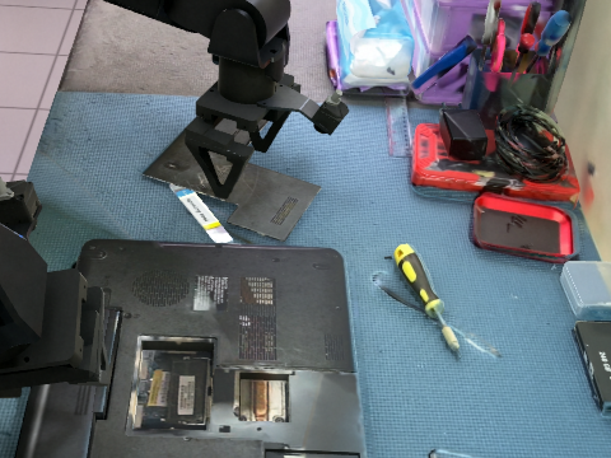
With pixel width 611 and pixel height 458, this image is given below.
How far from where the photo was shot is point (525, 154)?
1047mm

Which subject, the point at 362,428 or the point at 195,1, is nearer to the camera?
the point at 362,428

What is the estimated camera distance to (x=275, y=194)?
1018 mm

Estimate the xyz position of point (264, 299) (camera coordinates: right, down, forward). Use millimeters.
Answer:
(-36, 62, 850)

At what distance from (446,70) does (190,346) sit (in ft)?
1.636

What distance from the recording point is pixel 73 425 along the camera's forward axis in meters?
0.725

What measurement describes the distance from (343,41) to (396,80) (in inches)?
3.66

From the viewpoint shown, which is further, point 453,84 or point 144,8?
point 453,84

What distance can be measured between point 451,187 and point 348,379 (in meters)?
0.323

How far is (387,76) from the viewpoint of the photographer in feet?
3.906

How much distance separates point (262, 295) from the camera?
854mm

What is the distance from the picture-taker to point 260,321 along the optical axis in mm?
828

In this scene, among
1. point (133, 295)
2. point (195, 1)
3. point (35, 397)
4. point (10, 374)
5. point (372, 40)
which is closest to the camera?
point (10, 374)

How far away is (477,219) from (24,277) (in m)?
0.551

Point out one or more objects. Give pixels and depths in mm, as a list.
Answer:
- red tool case [474,176]: 1039 mm
- coiled black cable [541,152]: 1010 mm
- blue white tissue pack [387,43]: 1162 mm

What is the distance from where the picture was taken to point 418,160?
1.053 m

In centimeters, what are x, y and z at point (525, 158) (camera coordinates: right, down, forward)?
(23.3, -7.5, 102.1)

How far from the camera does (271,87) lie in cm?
94.4
